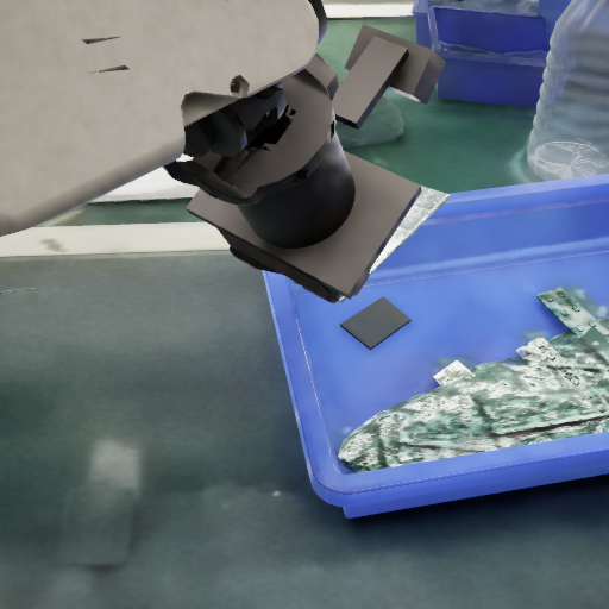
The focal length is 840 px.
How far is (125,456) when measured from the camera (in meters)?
0.55

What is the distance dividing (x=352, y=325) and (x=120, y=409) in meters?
0.18

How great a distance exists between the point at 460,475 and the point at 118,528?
0.687 feet

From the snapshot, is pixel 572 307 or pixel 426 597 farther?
pixel 572 307

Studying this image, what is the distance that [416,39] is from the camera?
92.9 centimetres

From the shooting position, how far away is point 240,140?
30.1 cm

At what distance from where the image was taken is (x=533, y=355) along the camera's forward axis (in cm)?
58.4

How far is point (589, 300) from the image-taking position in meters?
0.64

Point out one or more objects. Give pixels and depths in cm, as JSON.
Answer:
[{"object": "mottled rectangular strip", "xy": [563, 366], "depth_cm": 56.8}, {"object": "small blue parts bin", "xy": [482, 69], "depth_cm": 82.3}]

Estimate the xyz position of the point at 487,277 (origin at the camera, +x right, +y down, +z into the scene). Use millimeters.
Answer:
(144, -21, 663)

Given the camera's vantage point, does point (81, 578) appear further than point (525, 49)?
No

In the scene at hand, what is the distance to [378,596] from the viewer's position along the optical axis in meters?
0.48

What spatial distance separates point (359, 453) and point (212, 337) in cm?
15.5

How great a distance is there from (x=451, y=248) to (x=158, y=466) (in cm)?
27.8

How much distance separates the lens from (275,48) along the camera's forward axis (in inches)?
10.82

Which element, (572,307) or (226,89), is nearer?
(226,89)

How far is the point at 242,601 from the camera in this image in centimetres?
47.8

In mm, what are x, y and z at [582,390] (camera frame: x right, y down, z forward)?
(182, 57, 553)
